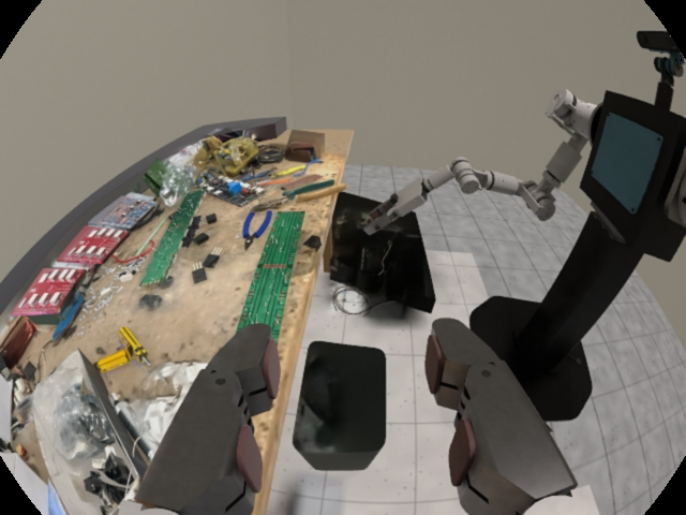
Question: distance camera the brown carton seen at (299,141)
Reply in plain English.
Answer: Estimated at 25.3 in.

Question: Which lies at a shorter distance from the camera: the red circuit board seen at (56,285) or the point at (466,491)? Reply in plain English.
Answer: Should be the point at (466,491).

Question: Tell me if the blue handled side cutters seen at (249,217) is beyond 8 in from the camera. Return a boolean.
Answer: true

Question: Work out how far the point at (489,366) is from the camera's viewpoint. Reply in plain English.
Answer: It's roughly 4.3 in from the lens.

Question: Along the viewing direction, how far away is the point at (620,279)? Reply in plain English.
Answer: Close to 16.7 in.

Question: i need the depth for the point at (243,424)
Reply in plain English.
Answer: It's 3.5 in away.

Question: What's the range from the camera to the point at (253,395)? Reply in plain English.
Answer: The camera is 4.9 in from the point at (253,395).

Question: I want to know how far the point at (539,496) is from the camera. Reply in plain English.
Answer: It's 1.7 in away.

